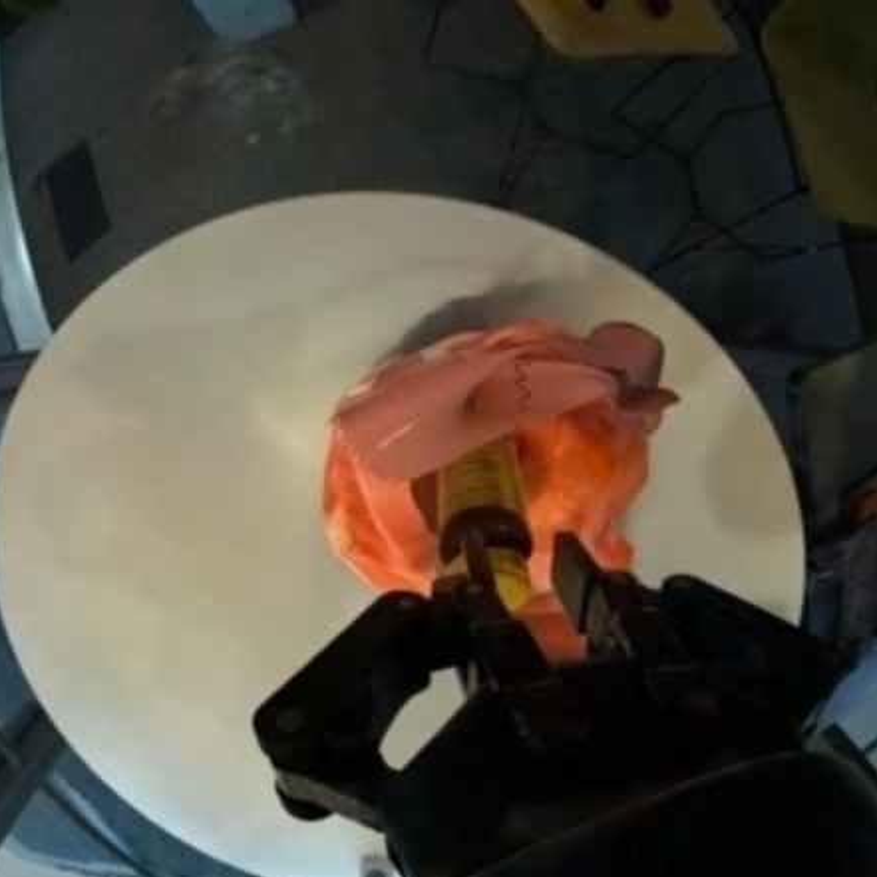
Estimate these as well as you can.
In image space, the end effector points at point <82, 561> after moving down.
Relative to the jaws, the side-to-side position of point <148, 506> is 25.3 cm to the left.
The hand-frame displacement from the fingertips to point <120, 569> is 30.2 cm to the left, 9.8 cm down and 15.7 cm forward.
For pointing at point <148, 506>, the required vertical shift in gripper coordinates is down.
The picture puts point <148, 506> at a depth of 32.2 cm.
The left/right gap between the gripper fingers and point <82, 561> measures 34.9 cm to the left.
